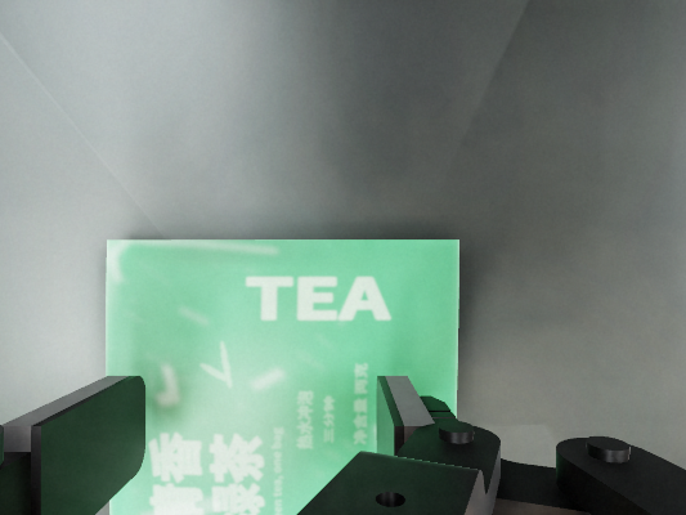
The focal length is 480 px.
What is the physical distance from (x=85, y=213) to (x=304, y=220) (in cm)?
5.9

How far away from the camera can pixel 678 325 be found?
0.407 ft

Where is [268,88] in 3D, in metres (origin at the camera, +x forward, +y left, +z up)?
(0.130, 0.020, 0.046)

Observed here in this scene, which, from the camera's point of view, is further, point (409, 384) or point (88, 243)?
point (88, 243)

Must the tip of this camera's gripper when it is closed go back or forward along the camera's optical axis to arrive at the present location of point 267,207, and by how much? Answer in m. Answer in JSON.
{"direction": "forward", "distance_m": 0.021}

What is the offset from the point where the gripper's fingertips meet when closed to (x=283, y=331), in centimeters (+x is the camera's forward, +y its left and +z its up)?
(1.3, -0.4, 1.9)

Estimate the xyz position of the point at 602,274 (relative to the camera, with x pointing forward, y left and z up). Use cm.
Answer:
(12.7, -6.9, -0.5)

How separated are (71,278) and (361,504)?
119 mm

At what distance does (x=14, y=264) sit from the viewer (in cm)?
13.1

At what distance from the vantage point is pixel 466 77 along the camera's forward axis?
0.130 meters

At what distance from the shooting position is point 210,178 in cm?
13.0

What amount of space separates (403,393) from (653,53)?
11.1cm

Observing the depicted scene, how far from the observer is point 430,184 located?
129 millimetres

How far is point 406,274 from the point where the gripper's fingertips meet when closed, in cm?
5.0

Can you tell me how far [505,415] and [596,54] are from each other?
99mm

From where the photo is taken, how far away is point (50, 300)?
0.428ft

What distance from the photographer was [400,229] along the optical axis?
0.129 meters

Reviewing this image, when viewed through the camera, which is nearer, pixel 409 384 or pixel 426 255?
pixel 409 384

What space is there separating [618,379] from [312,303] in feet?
0.273

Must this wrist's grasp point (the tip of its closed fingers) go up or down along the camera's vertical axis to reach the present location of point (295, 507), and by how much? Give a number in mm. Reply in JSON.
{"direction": "down", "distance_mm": 27}

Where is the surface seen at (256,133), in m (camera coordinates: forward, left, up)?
(0.130, 0.023, 0.034)

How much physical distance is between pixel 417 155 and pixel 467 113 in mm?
18

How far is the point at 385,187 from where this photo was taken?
0.130 meters

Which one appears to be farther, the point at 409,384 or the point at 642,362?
the point at 642,362

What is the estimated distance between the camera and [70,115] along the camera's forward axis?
0.430 feet
